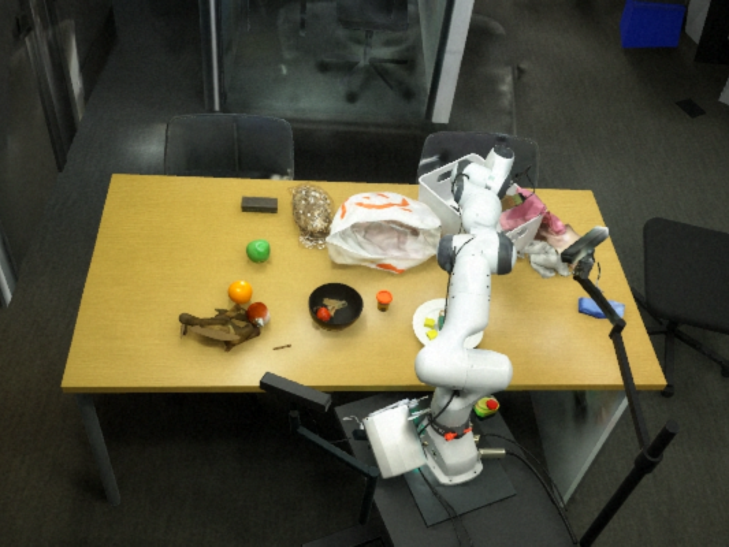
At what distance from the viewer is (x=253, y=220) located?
2.710 metres

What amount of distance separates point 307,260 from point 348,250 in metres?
0.172

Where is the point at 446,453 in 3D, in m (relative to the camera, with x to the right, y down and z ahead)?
(0.227, 0.497, 2.126)

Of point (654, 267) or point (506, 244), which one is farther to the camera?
point (654, 267)

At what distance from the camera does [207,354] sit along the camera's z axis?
2.304 m

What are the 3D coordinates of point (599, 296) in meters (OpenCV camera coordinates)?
(0.623, 0.060, 2.030)

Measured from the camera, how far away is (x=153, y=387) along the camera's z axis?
7.271 ft

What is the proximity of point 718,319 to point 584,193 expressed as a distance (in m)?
0.758

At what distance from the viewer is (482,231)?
6.911 ft

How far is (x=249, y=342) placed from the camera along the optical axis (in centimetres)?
234.9

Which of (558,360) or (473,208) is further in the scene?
(558,360)

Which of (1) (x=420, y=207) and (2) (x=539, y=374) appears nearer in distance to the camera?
(2) (x=539, y=374)

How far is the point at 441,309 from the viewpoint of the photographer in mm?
2507

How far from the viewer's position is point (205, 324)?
90.06 inches

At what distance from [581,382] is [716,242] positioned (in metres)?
1.442

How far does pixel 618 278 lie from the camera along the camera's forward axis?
269.3 centimetres

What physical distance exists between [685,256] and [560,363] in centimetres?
124.5
